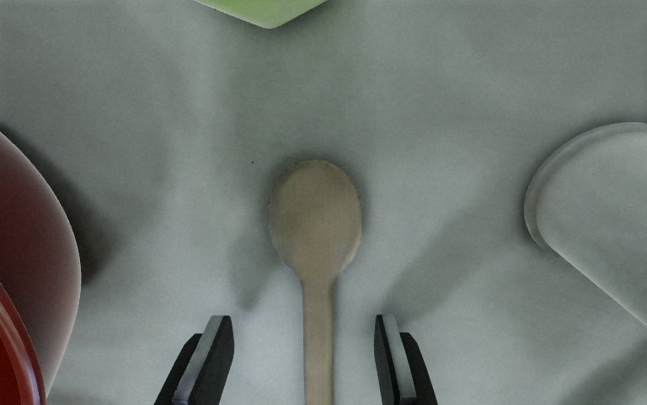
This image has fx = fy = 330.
Question: How far is point 126,353 from the end of the gripper fingers?
Answer: 0.092 metres

Question: Lining up with point 69,386 — what's the left/right and up/down move for the gripper?
Answer: left 0.125 metres and down 0.057 metres

Question: How far is point 98,386 from the end of the gripper fingers?
Answer: 0.122 metres

Question: In the direction the gripper is pointing, how far off is point 69,386?
Answer: 0.016 metres

